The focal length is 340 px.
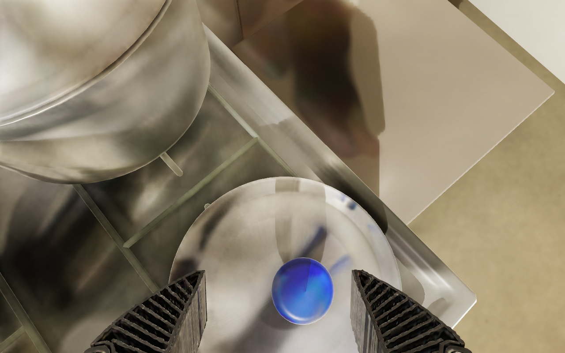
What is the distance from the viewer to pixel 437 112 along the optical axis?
2.333ft

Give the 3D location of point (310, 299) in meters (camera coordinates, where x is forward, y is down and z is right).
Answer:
(0.209, 0.076, 0.018)

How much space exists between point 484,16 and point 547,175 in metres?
0.672

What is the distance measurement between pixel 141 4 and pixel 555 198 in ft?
4.654

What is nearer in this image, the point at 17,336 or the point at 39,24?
the point at 39,24

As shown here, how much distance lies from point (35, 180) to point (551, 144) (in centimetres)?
150.3

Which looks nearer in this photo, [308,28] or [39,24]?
[39,24]

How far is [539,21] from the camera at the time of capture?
1.220 meters

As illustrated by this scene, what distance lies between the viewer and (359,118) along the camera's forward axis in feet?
2.316

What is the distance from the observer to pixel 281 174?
323 millimetres

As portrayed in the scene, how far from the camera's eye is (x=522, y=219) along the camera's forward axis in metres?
1.138

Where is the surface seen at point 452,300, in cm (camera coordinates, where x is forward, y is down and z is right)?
(28.4, 10.4, 14.3)

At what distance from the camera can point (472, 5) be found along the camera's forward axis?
1.376 m

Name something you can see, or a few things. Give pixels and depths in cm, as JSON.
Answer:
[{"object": "large pot", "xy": [107, 139], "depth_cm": 22.1}]

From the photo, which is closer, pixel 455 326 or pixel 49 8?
pixel 49 8

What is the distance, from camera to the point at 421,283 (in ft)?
0.969

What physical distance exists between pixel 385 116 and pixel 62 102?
2.094 feet

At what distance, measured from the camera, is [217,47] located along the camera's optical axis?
353mm
